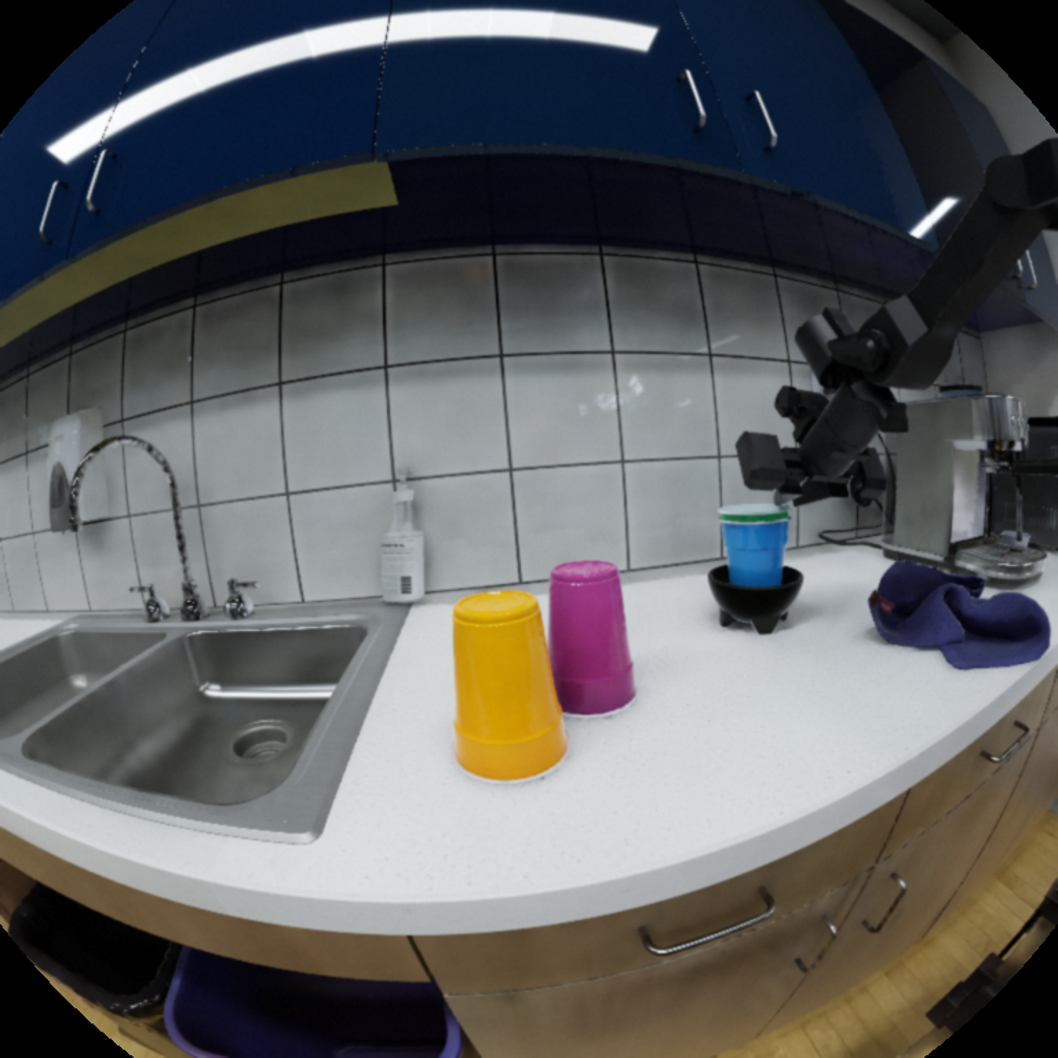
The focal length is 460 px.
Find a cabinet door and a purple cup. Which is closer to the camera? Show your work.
Cabinet door: at (263, 110), depth ≈ 31.3 cm
Purple cup: at (595, 689), depth ≈ 35.2 cm
Depths: 31.3 < 35.2
Closer to the camera: cabinet door
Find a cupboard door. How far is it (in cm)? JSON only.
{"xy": [825, 154], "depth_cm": 39.9}
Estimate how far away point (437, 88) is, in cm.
33.8
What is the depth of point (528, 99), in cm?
35.3
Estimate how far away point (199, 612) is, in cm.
64.5
